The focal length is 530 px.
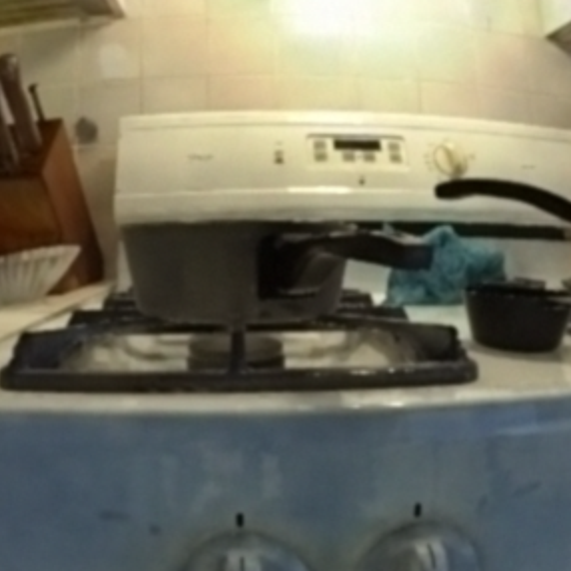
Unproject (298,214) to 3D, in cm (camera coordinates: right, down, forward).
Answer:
(1.8, -9.6, 71.9)

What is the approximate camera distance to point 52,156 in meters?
0.58

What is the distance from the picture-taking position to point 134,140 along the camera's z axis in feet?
2.36

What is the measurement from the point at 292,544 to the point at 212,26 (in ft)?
2.70

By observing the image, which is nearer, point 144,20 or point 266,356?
point 266,356

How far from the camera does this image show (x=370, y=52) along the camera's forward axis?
33.14 inches

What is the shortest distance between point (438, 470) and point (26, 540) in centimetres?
17.8

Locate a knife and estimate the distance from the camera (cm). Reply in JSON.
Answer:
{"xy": [14, 84], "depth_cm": 49.4}

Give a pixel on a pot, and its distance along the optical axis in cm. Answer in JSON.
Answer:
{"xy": [288, 274], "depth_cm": 28.2}

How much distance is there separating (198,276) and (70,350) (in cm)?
11.8

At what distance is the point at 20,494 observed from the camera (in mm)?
192

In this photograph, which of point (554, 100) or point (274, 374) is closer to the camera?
point (274, 374)

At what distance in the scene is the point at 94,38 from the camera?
79.5 centimetres

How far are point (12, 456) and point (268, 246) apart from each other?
0.553ft

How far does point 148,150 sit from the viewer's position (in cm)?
71.7

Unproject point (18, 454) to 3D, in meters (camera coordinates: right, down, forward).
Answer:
(-0.110, 0.070, 0.194)

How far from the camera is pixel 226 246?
28.7 cm

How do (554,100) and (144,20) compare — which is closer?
(144,20)

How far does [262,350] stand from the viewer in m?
0.34
